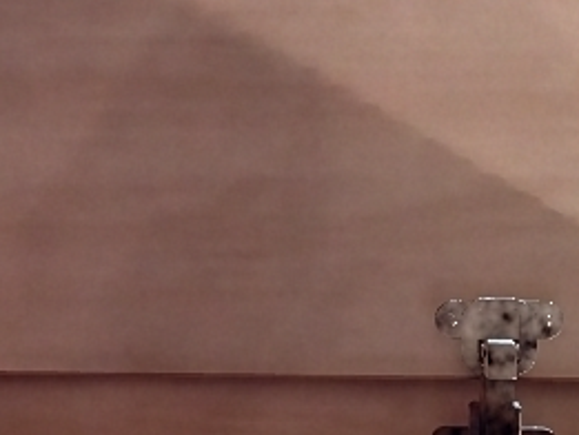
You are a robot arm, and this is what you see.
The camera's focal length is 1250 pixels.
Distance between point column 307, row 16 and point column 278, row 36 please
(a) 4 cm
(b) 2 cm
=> b
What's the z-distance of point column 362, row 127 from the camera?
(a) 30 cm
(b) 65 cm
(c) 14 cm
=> b
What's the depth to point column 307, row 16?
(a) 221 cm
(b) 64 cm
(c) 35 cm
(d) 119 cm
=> b
